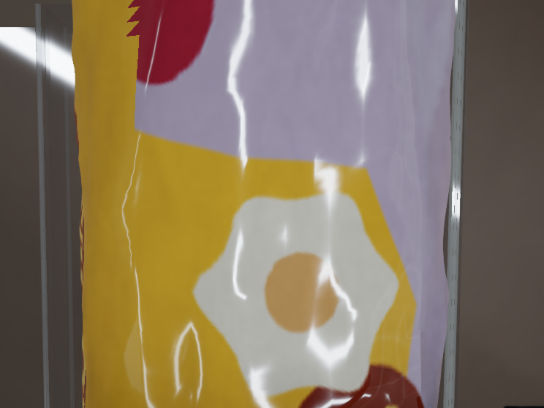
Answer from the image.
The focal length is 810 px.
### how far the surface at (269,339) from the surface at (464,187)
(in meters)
0.318

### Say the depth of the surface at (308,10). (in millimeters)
106

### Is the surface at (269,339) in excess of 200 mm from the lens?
no

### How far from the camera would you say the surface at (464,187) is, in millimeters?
411

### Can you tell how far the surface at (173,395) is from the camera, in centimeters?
11.3

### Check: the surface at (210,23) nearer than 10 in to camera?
yes

